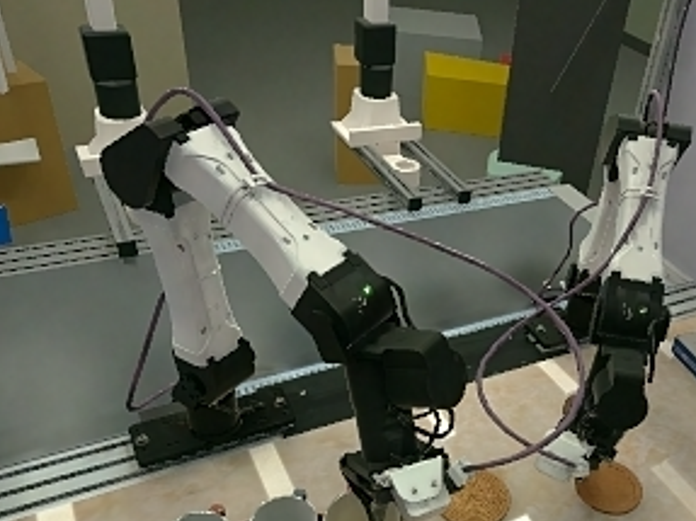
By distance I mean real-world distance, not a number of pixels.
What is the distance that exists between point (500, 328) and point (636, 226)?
0.439 m

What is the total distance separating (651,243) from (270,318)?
65.1 centimetres

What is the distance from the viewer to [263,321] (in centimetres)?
121.4

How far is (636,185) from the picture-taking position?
80.5 cm

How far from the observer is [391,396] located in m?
0.662

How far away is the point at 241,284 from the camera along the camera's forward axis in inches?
51.22

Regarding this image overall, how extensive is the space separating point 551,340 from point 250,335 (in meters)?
0.481

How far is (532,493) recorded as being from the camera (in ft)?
2.927

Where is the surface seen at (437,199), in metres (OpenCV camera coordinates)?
(0.202, -0.131, 1.583)

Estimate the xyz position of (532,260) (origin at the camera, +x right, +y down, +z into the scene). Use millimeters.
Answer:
(364, -1, 1379)

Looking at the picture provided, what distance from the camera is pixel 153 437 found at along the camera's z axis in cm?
96.8

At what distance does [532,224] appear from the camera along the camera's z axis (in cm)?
150.1

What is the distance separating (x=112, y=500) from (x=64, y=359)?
0.293 metres

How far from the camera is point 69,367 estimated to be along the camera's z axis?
1122 millimetres

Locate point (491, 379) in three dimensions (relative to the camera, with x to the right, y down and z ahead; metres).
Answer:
(0.223, 0.184, 1.083)

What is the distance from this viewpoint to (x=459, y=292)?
1.286 m
